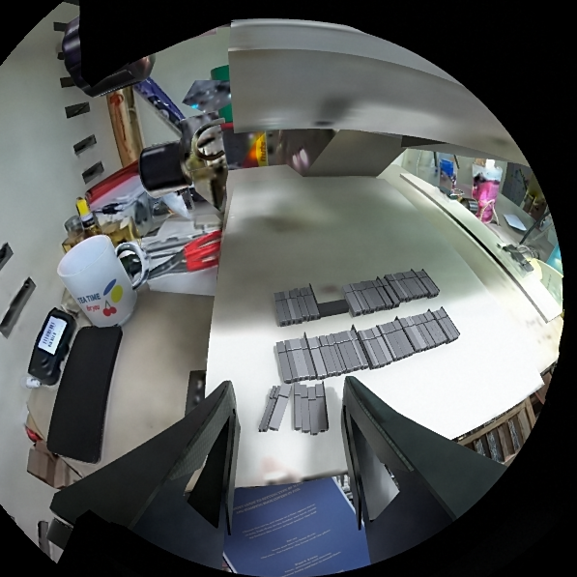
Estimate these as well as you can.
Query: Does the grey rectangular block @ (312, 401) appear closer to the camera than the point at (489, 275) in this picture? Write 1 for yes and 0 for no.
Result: 1
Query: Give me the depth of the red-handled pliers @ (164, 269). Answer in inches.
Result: About 13.4 inches from the camera.
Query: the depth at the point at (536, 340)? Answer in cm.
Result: The point at (536, 340) sits about 12.4 centimeters away.
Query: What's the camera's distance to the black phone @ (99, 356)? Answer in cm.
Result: Its depth is about 22.9 centimeters.
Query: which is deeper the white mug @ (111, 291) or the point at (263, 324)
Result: the white mug @ (111, 291)
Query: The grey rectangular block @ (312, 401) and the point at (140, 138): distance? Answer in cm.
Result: The distance is about 64.2 centimeters.
